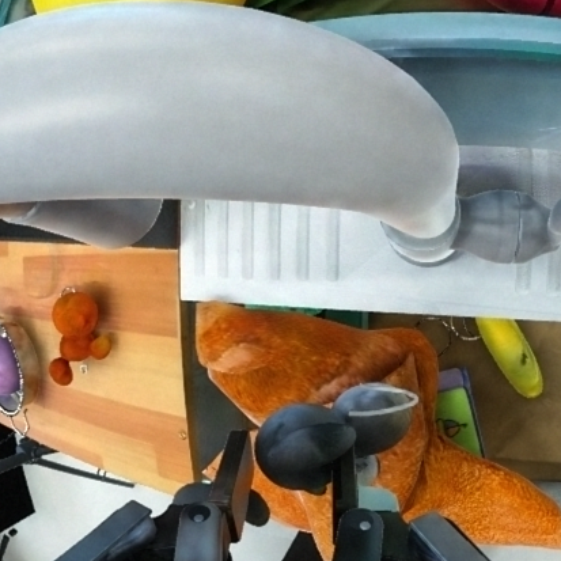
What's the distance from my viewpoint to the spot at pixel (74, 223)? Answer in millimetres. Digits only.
97
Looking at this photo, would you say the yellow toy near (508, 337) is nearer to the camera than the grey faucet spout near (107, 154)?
no
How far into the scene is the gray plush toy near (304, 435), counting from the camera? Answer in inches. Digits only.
4.7
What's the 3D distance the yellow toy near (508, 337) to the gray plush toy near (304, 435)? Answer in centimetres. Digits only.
20.5
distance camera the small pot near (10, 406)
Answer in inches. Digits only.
14.1
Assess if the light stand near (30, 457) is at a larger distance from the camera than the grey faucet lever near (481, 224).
yes
